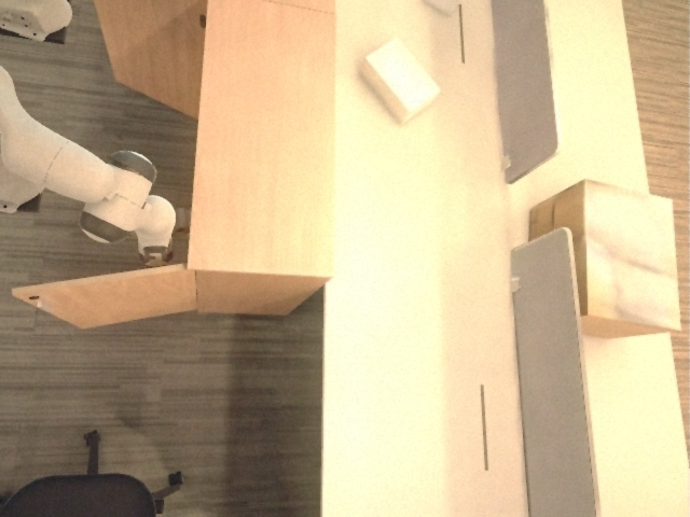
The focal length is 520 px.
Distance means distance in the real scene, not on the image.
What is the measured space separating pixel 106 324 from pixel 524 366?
1.602 metres

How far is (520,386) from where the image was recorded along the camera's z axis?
1729 mm

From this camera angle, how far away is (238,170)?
150.1cm

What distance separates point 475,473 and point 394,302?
59.7 cm

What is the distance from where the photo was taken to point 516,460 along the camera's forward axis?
1.679 m

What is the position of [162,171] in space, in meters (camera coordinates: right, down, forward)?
(-0.828, -0.393, 2.338)

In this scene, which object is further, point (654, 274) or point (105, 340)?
point (105, 340)

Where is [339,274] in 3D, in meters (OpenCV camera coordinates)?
(-0.019, 0.050, 1.666)

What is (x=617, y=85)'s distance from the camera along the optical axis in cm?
218.8

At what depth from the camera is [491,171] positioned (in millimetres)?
1915

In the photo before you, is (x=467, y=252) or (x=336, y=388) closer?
(x=336, y=388)

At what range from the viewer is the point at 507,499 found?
5.381 ft

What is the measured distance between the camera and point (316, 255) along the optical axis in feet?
4.933

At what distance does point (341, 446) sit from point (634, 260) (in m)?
1.075

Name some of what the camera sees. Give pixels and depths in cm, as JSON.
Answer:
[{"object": "white box", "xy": [416, 91], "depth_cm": 180.6}, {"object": "wooden panel", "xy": [67, 301], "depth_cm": 149.0}]

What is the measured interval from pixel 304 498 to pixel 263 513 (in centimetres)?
17.7

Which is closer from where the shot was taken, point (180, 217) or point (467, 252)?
point (180, 217)

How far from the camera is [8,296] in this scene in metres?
2.059
